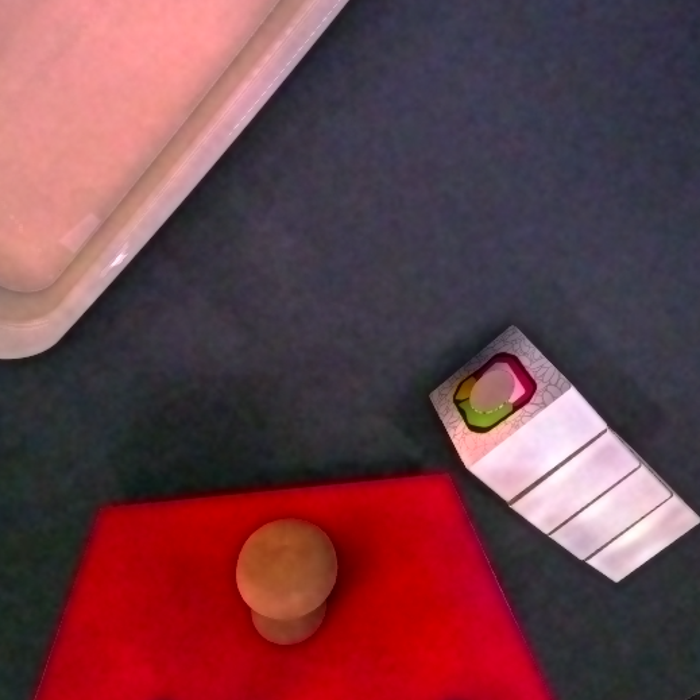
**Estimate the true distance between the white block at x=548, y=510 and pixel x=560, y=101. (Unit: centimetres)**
12.1 cm or so.

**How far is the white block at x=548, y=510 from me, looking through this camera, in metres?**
The white block at x=548, y=510 sits about 0.162 m away.

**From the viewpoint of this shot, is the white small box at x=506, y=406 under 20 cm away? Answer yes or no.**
yes

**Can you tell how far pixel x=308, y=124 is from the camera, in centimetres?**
Estimated at 12.9 cm.

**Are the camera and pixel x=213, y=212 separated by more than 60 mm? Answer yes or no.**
yes

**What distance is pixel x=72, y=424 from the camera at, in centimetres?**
That's 16.2 cm.

